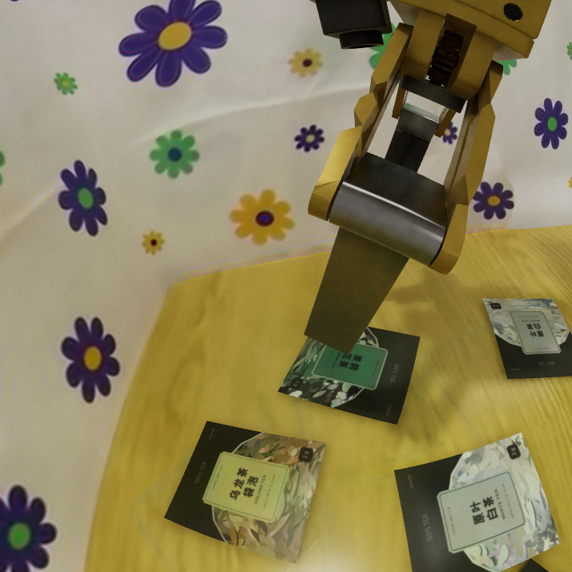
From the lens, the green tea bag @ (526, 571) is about 67 mm away.
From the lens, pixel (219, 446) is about 179 mm away.
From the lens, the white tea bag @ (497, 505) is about 104 mm away.
